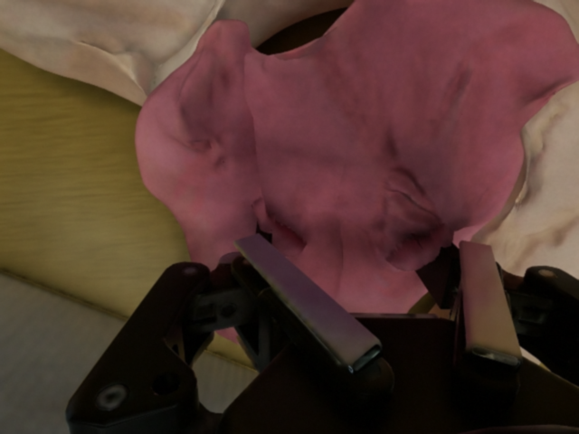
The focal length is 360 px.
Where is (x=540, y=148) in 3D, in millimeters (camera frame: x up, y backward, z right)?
(30, -159, 110)

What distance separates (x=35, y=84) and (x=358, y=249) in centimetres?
17.3

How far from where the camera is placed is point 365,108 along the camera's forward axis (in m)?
0.129

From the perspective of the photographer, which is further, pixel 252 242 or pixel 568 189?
pixel 568 189

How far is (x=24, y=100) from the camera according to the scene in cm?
17.9

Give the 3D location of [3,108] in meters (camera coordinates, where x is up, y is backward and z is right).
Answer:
(0.054, -0.180, -0.142)

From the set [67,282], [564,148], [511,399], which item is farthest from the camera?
[67,282]

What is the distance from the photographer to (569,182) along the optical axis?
15.9cm

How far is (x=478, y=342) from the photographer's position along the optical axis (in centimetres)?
7.6

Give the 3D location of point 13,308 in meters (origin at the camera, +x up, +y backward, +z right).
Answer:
(-0.050, -0.197, -0.150)

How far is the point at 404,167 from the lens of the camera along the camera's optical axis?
0.138 meters

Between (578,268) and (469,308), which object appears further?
(578,268)

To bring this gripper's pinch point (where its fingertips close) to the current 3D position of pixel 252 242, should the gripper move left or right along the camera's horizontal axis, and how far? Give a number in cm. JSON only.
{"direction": "left", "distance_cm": 3.6}

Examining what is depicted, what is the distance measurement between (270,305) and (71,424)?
1.87 inches

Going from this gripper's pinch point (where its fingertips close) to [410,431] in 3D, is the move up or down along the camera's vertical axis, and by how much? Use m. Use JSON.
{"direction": "down", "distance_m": 0.032}

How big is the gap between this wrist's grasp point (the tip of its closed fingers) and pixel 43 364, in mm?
160

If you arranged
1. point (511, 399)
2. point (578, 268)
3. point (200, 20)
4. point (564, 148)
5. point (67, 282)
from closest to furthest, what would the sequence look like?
point (511, 399) < point (200, 20) < point (564, 148) < point (578, 268) < point (67, 282)

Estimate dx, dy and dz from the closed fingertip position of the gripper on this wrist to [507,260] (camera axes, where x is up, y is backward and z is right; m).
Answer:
(-0.015, -0.014, 0.088)

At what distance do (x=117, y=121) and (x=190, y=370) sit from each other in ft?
0.493

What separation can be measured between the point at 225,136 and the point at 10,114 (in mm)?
127

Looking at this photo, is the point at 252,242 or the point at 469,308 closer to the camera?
the point at 469,308

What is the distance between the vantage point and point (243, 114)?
0.132 m

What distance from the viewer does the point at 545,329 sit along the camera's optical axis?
0.393 feet

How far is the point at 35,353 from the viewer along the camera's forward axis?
0.183 metres

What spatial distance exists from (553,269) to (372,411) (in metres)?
0.090

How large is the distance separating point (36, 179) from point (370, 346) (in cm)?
20.1

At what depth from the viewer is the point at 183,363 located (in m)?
0.078
